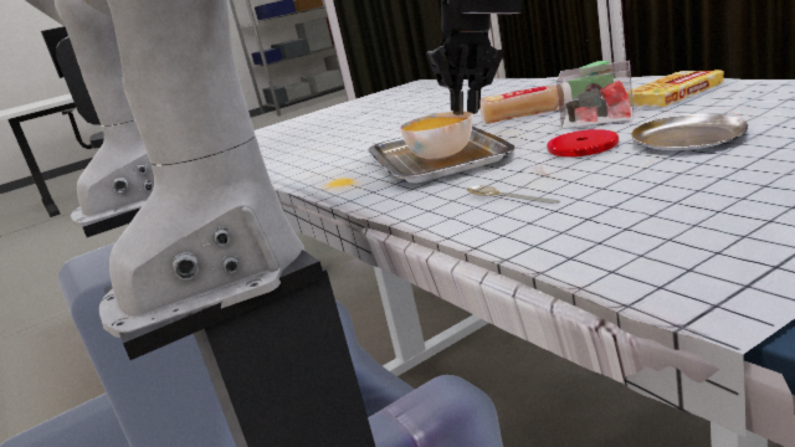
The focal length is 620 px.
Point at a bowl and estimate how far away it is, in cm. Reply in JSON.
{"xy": [456, 137], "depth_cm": 93.8}
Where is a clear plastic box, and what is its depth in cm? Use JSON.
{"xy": [583, 109], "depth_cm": 97.8}
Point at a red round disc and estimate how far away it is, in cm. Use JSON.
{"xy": [575, 148], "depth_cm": 84.7}
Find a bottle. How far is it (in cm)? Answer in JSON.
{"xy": [508, 106], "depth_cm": 111.1}
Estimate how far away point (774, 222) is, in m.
0.560
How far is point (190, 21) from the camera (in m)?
0.547
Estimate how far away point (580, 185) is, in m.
0.748
